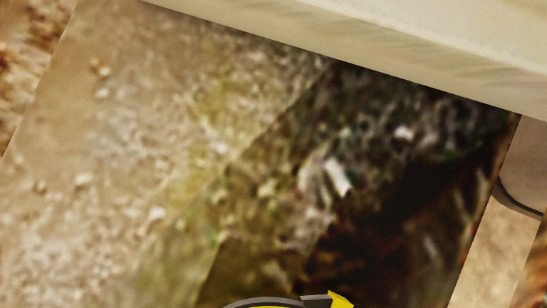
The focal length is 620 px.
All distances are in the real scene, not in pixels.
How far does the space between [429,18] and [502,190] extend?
0.778m

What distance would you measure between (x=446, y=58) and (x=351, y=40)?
0.096 ft

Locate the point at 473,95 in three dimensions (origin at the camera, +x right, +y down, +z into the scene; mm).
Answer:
(69, -20, 212)

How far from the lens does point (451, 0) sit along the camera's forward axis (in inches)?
6.83

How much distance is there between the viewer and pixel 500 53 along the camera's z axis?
0.173 metres

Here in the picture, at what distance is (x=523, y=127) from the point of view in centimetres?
84.2

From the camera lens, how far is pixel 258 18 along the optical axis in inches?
7.79

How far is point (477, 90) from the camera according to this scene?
20.5cm

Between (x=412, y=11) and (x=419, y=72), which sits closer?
(x=412, y=11)

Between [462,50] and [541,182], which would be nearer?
[462,50]

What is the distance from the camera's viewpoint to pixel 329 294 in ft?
0.664

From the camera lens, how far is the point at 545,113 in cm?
20.7

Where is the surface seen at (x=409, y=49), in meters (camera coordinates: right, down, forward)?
(0.041, -0.031, 0.184)

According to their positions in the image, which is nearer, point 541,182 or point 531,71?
point 531,71

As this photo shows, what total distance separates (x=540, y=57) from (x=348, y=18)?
0.055 m

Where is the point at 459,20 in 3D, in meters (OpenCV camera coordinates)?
(0.052, -0.038, 0.173)

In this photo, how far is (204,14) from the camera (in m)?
0.210

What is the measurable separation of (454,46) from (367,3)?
2.7 cm

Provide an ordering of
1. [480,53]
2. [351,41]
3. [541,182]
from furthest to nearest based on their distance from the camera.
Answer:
1. [541,182]
2. [351,41]
3. [480,53]

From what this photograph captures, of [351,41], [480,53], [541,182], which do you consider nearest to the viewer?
[480,53]

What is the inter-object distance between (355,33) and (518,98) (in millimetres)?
60

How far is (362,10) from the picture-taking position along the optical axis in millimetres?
172
